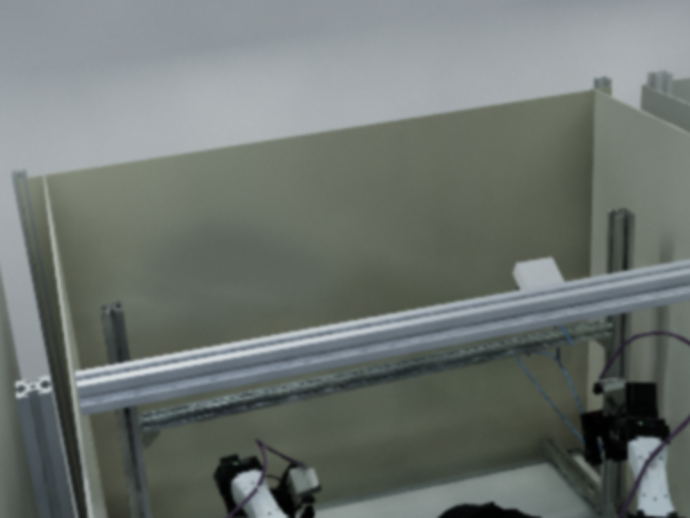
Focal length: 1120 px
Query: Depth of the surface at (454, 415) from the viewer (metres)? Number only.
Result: 2.77
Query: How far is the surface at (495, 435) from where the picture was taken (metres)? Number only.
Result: 2.83
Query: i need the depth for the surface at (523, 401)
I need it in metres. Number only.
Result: 2.82
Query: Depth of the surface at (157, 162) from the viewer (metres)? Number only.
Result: 2.31
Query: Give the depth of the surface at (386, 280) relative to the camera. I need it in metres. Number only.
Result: 2.58
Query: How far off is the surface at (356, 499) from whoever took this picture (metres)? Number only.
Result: 2.74
